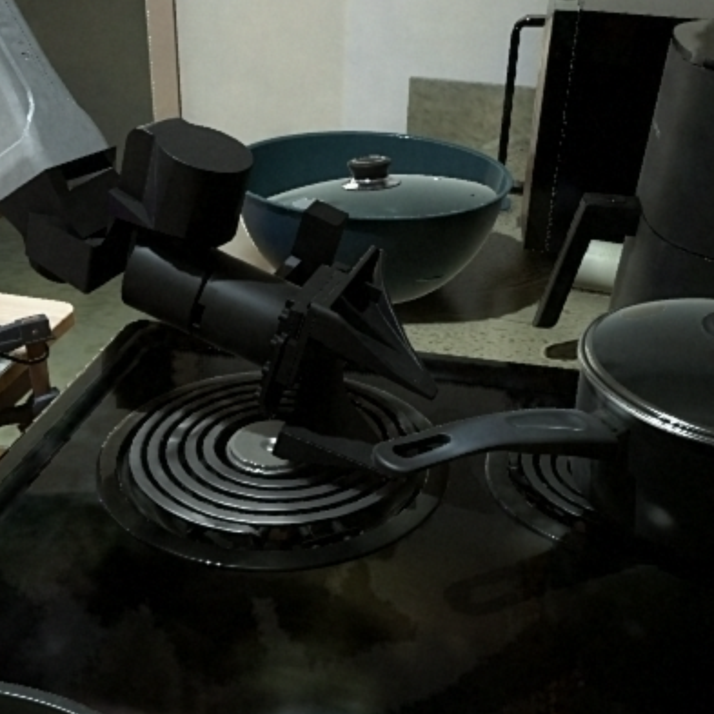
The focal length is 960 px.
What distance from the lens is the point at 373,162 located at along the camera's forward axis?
97.7 centimetres

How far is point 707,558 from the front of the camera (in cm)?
52.6

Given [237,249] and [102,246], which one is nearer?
[102,246]

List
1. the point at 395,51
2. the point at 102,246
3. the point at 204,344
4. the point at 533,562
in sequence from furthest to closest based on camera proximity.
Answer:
the point at 395,51, the point at 204,344, the point at 102,246, the point at 533,562

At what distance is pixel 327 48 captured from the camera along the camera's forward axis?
5.089 feet

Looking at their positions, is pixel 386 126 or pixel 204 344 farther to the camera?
pixel 386 126

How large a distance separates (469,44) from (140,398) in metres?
0.997

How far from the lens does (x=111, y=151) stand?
63.9 cm

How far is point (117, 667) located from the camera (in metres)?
0.477

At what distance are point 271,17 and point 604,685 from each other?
51.47 inches

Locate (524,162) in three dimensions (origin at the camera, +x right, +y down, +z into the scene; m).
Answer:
(0.258, -0.299, 1.492)

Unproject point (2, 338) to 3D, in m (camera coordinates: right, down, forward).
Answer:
(-0.362, -0.018, 0.999)

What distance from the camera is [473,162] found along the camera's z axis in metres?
1.070

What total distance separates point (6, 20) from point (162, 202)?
0.515ft

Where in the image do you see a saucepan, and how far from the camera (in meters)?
[656,489], 0.525 meters

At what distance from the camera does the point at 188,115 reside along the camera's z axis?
1.647 meters

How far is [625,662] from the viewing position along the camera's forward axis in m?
0.487

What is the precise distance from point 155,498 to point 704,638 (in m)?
0.328
